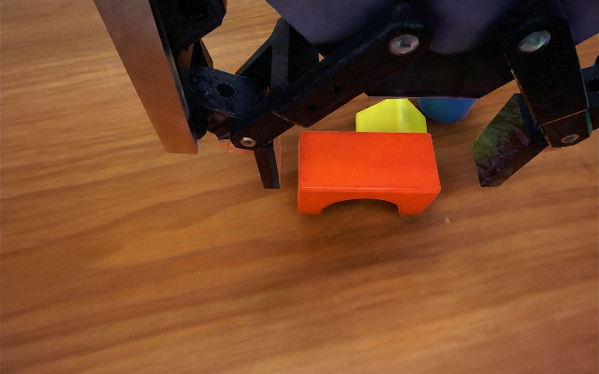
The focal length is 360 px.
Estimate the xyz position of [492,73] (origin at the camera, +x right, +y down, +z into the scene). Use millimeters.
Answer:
(48, -28, 88)

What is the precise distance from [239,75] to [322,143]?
5.4cm

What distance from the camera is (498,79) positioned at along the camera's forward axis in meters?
0.091

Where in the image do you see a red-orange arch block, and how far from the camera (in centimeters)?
(401,165), 15.4 centimeters

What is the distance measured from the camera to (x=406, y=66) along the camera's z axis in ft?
0.280

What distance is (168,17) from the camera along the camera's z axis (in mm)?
69

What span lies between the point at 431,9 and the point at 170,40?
54 millimetres

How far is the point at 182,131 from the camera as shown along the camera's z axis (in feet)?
0.324

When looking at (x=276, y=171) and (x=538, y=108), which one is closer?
(x=538, y=108)

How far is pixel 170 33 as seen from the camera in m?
0.072

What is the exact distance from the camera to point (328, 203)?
162 mm

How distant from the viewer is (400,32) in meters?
0.068

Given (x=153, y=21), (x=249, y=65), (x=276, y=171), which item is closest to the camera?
(x=153, y=21)

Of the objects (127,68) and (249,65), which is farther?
(249,65)

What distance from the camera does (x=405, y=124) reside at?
0.175 m

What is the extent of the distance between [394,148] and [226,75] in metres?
0.081

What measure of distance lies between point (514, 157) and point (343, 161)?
64 millimetres

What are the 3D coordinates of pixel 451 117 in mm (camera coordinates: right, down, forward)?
(83, -38, 194)
